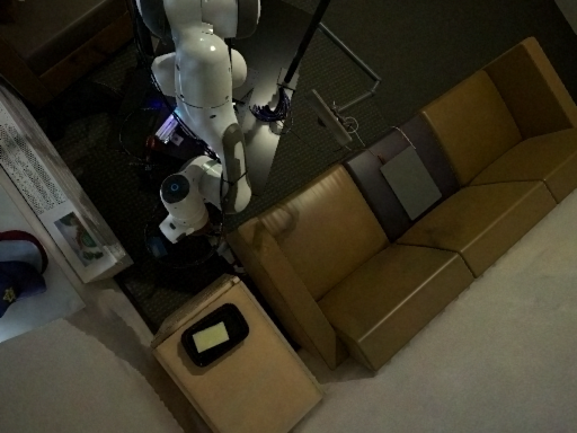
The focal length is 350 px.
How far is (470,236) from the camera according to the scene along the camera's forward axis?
148.9cm

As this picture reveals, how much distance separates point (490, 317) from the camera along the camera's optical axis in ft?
3.942

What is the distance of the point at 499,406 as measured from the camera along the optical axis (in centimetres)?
87.2

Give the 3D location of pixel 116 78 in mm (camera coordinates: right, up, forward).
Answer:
(-998, 801, 2016)

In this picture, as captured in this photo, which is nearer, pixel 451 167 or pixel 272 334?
pixel 272 334

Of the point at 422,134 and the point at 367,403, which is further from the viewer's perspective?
the point at 422,134

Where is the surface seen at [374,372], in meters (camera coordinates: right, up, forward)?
(0.328, -0.594, 1.323)

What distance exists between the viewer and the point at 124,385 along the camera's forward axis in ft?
3.518

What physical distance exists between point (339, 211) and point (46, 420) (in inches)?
54.11

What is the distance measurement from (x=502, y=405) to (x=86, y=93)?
2231mm

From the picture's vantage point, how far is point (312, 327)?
140.5 centimetres

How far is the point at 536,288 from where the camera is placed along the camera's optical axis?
3.913 feet

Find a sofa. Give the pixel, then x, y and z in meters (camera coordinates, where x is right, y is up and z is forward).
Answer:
[420,286], at (0.523, -0.278, 1.371)

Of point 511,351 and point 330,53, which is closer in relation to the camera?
point 511,351

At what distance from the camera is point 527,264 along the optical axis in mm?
1351

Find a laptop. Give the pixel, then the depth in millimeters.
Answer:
[413, 188], 1875 millimeters

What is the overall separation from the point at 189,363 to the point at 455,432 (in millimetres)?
853

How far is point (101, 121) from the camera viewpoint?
1.964 meters

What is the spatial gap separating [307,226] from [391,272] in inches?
17.61

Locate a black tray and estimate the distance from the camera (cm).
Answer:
(229,316), 129.0 cm
